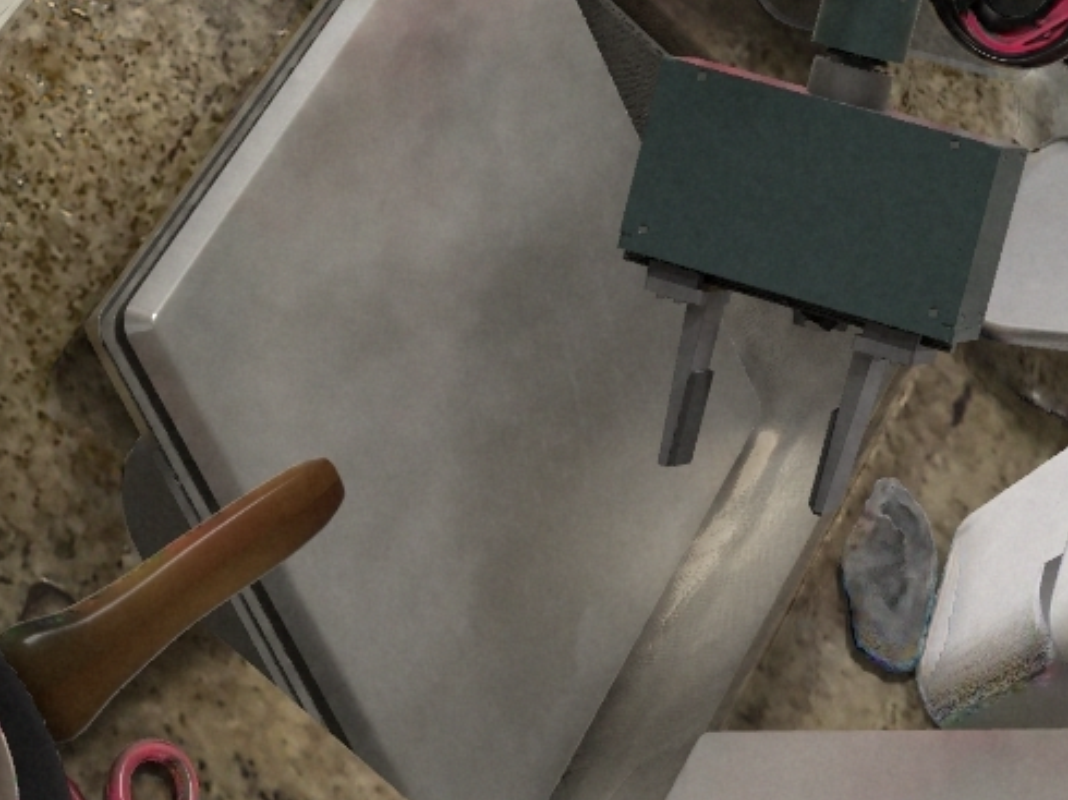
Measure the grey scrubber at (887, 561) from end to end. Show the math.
Actual size ≈ 8.8 cm
Edge pixels: (874, 490), (908, 671)
Apparent size = sqrt((908 - 874)^2 + (671 - 490)^2) = 184 px
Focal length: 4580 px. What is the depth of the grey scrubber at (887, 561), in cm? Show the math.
Depth = focal length * actual size / apparent size = 4580 * 8.8 / 184 = 219.0 cm
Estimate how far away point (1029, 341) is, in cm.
216.6
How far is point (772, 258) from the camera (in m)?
1.890
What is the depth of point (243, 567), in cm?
182.0
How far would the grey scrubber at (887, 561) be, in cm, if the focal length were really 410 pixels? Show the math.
Depth = focal length * actual size / apparent size = 410 * 8.8 / 184 = 19.6 cm
